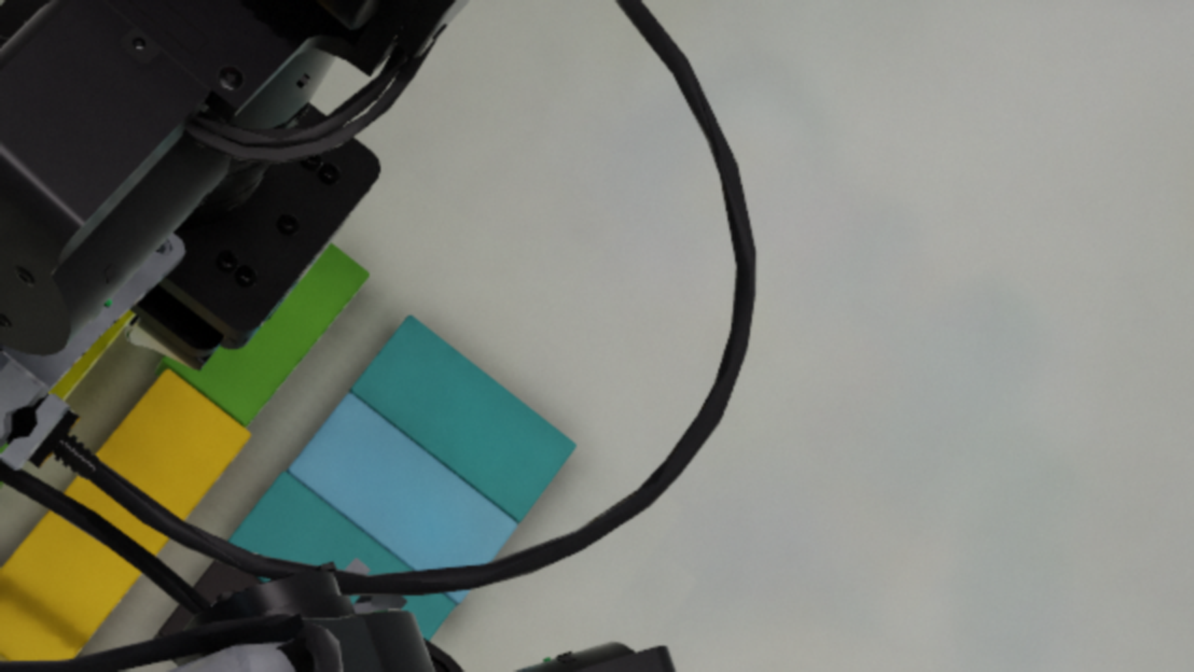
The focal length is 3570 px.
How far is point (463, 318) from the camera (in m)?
1.06
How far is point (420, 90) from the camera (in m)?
1.08
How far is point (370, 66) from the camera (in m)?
0.80
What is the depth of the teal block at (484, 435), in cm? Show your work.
Physical size ≈ 6.2 cm
Edges: (377, 355), (548, 483)
Size in pixels = √((548 − 377)² + (483 − 355)²) = 214 px
Distance = focal length × physical size ÷ size in pixels = 3570 × 6.2 ÷ 214 = 103.4 cm
